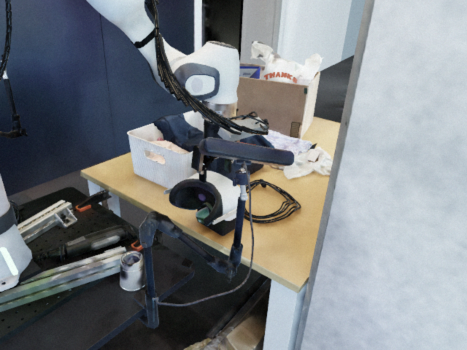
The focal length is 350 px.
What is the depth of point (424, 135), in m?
0.57
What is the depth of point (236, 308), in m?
1.33
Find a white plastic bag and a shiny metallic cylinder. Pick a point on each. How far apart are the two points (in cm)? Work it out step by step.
White plastic bag: at (279, 74), depth: about 160.4 cm
Shiny metallic cylinder: at (128, 275), depth: about 78.7 cm
Offset in the image plane: about 81.7 cm
Depth offset = 160.4 - 78.7 = 81.7 cm
Straight-line distance = sqrt(offset in the image plane^2 + depth offset^2) = sqrt(81.7^2 + 81.7^2) = 115.5 cm
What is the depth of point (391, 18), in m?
0.54
